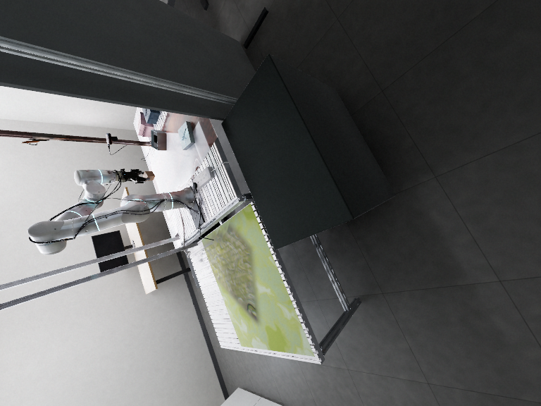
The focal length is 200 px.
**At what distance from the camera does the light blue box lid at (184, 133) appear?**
141 centimeters

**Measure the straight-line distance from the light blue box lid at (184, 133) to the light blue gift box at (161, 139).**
41 centimeters

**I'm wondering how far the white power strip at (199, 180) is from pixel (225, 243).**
50 centimeters

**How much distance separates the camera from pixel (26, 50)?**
65 centimeters

